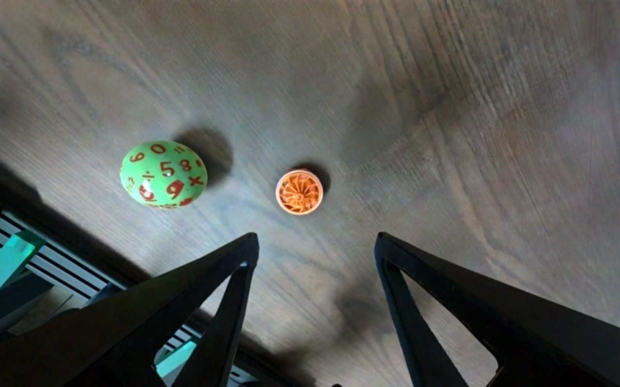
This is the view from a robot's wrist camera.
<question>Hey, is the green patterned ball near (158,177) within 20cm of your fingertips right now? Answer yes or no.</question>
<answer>yes</answer>
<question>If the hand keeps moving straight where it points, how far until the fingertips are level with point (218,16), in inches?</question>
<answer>roughly 5.6in</answer>
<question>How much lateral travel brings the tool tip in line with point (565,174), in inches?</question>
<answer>12.6in to the right</answer>
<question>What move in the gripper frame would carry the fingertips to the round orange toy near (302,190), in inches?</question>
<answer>0.5in to the left / 0.5in down / 3.8in forward</answer>
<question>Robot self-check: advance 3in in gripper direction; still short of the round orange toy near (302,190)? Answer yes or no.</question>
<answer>yes</answer>
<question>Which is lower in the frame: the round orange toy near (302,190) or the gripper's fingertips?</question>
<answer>the gripper's fingertips</answer>
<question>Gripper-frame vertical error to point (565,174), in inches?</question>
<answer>0.4in down</answer>
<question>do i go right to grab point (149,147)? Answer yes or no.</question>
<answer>no</answer>
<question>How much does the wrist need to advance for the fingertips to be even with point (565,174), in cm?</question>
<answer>roughly 14.1cm</answer>
